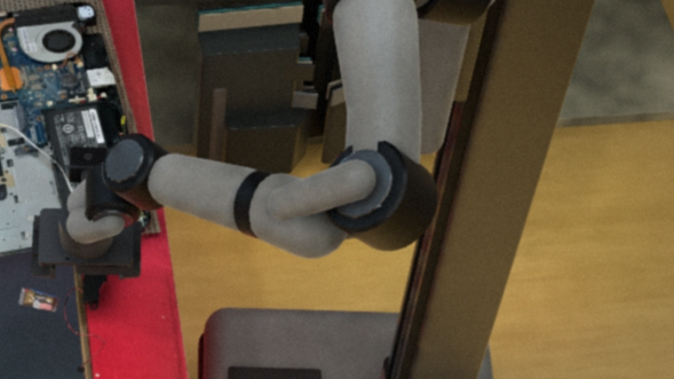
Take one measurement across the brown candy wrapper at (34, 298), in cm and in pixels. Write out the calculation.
True size ≈ 4.5 cm
Endpoints: (20, 295), (58, 304)
Size in the image = √((58 - 20)² + (304 - 295)²) = 39 px
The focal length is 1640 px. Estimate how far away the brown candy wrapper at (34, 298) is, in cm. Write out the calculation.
Depth = focal length × true size / size in the image = 1640 × 4.5 / 39 = 189.2 cm
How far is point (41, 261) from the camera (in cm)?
176.1
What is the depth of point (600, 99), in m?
3.278
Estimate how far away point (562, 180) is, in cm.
318.0
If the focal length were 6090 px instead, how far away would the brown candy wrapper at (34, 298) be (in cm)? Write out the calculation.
Depth = focal length × true size / size in the image = 6090 × 4.5 / 39 = 702.7 cm
